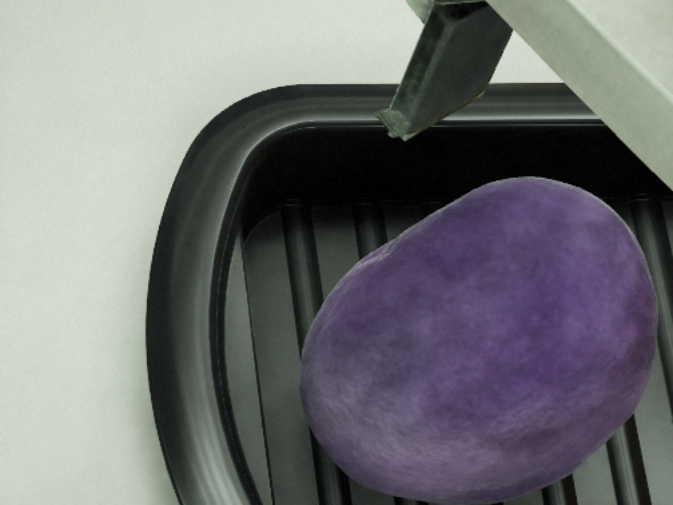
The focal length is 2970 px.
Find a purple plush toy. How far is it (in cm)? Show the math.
Pixel: (419, 388)
Opposite edges: (328, 456), (642, 250)
Size in the image = √((642 − 328)² + (456 − 250)²) = 376 px
Physical size ≈ 8.0 cm
Distance = focal length × physical size ÷ size in the image = 2970 × 8.0 ÷ 376 = 63.2 cm
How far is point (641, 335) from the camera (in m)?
0.627
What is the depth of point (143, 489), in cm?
66.2
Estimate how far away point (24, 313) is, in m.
0.679
